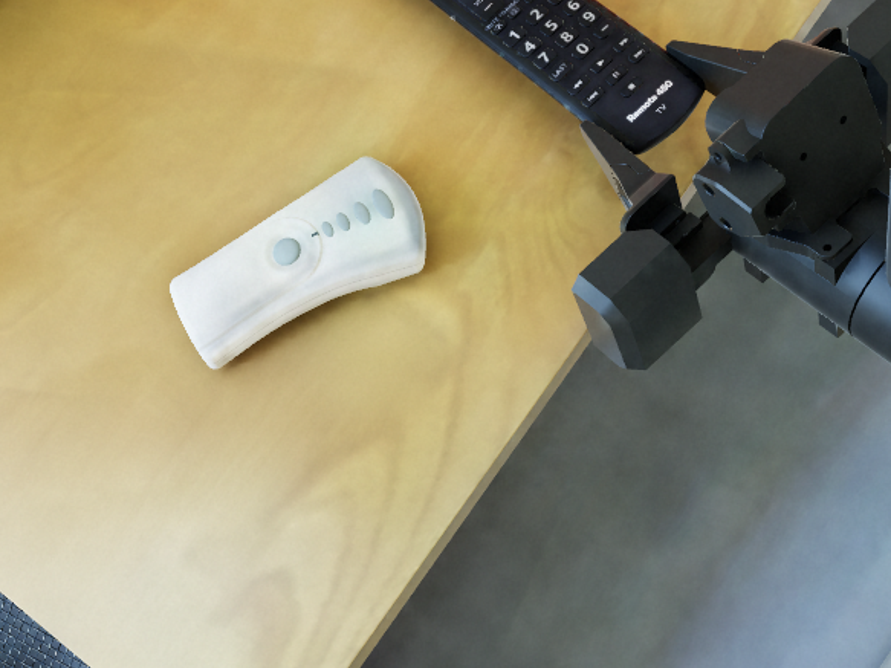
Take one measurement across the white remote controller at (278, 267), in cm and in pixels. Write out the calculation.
Physical span ≈ 12.7 cm
Edge pixels: (179, 316), (417, 201)
Span in pixels = √((417 − 179)² + (316 − 201)²) = 264 px
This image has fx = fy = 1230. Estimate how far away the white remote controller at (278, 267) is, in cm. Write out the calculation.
Distance from the camera = focal length × physical span / span in pixels = 1230 × 12.7 / 264 = 59.2 cm
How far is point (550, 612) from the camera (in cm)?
77.6
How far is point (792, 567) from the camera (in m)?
0.754
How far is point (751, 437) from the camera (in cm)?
77.9
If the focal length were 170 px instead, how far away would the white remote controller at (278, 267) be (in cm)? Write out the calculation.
Distance from the camera = focal length × physical span / span in pixels = 170 × 12.7 / 264 = 8.2 cm
